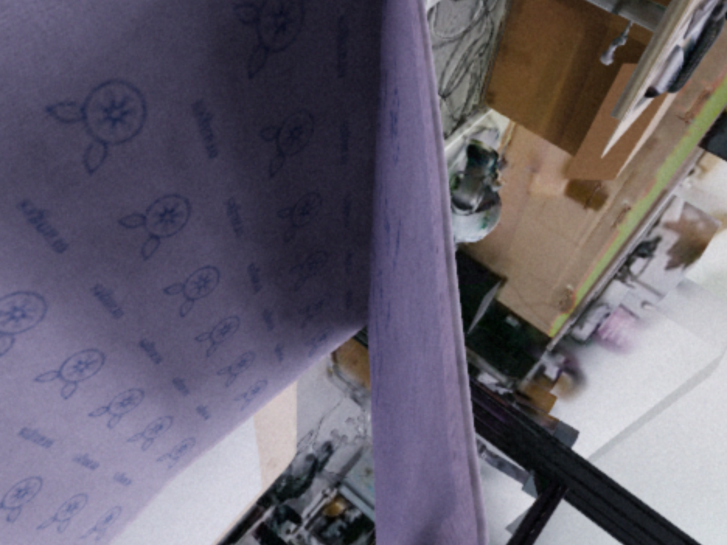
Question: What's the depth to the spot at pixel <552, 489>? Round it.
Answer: Roughly 132 cm.

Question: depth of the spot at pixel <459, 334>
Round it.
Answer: Estimated at 9 cm.

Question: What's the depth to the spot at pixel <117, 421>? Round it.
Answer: Roughly 30 cm.

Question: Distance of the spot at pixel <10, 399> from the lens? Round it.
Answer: 23 cm, roughly.

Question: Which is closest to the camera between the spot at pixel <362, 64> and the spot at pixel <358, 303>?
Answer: The nearer one is the spot at pixel <362, 64>.

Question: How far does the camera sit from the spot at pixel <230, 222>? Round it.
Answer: 25 cm or so.

